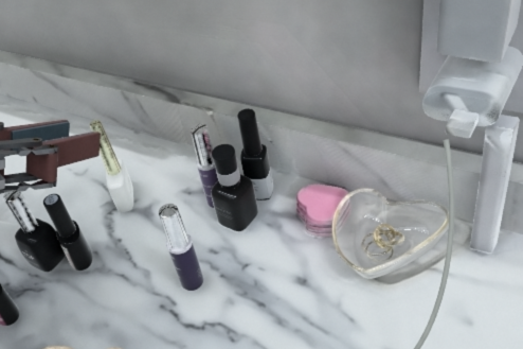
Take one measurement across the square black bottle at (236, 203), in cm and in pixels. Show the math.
True size ≈ 3.7 cm
Edges: (215, 209), (256, 198)
Apparent size = √((256 − 215)² + (209 − 198)²) = 42 px
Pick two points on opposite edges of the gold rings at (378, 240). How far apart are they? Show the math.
True size ≈ 2.4 cm
Edges: (369, 233), (392, 251)
Apparent size = √((392 − 369)² + (251 − 233)²) = 29 px
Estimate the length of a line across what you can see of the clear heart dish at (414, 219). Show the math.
True size ≈ 7.7 cm
Edges: (332, 226), (433, 246)
Apparent size = √((433 − 332)² + (246 − 226)²) = 103 px
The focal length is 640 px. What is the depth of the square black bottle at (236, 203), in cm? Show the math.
Distance = focal length × true size ÷ apparent size = 640 × 3.7 ÷ 42 = 56.4 cm
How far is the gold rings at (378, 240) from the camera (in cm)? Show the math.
Distance = focal length × true size ÷ apparent size = 640 × 2.4 ÷ 29 = 53.0 cm
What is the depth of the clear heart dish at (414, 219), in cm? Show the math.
Distance = focal length × true size ÷ apparent size = 640 × 7.7 ÷ 103 = 47.8 cm
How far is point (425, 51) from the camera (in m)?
0.45
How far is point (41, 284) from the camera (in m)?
0.57
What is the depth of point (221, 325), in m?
0.50
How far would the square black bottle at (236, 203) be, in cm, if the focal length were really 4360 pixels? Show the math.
Distance = focal length × true size ÷ apparent size = 4360 × 3.7 ÷ 42 = 384.1 cm
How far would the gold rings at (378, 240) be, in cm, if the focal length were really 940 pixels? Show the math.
Distance = focal length × true size ÷ apparent size = 940 × 2.4 ÷ 29 = 77.8 cm
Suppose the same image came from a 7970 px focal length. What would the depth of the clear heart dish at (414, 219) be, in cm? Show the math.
Distance = focal length × true size ÷ apparent size = 7970 × 7.7 ÷ 103 = 595.8 cm
